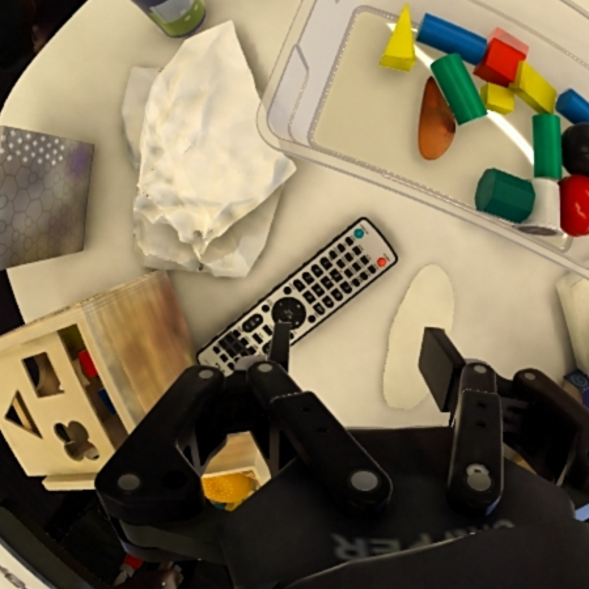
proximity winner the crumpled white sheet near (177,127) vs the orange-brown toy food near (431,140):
the crumpled white sheet
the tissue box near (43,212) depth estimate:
27.6 centimeters
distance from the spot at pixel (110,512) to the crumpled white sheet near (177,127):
25.9 centimeters
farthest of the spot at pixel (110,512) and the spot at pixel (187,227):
the spot at pixel (187,227)
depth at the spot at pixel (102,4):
28.9 centimeters
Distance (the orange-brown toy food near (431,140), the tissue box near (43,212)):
34.4 centimeters
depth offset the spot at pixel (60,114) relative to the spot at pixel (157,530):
25.3 centimeters
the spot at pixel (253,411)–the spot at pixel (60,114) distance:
38.8 centimeters
